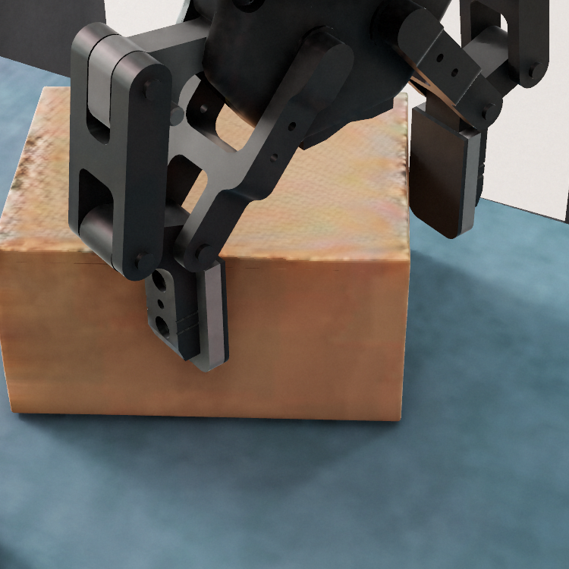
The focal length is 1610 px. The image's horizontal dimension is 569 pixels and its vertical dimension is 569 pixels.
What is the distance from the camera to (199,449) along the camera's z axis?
0.47 meters

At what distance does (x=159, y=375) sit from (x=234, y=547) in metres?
0.06

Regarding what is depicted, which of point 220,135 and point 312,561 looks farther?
point 220,135

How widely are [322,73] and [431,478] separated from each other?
130mm

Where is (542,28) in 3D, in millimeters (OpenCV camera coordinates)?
(72, -72, 452)

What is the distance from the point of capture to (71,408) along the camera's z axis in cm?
47.6

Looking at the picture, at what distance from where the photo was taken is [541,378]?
48.9 cm

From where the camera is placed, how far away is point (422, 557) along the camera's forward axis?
435 millimetres

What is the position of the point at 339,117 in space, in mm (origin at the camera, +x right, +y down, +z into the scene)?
(14, -43, 416)

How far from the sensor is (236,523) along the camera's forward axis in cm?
44.5

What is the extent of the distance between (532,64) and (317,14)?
91mm

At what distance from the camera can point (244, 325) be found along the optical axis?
17.82 inches

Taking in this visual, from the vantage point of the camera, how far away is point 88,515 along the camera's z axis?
448 millimetres

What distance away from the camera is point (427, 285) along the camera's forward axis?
0.52 metres

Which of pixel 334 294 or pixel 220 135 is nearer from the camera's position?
pixel 334 294

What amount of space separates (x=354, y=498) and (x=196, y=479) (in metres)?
0.05

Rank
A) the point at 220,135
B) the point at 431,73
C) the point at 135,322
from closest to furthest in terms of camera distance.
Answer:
the point at 431,73 < the point at 135,322 < the point at 220,135

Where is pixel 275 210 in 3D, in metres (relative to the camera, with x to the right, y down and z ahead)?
(-0.003, -0.021, 0.455)

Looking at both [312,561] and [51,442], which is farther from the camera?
[51,442]

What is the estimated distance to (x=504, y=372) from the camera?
491mm

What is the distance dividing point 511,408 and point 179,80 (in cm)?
15.9

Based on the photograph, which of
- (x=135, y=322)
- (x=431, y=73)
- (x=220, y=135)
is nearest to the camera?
(x=431, y=73)

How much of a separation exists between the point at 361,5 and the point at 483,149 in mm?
87
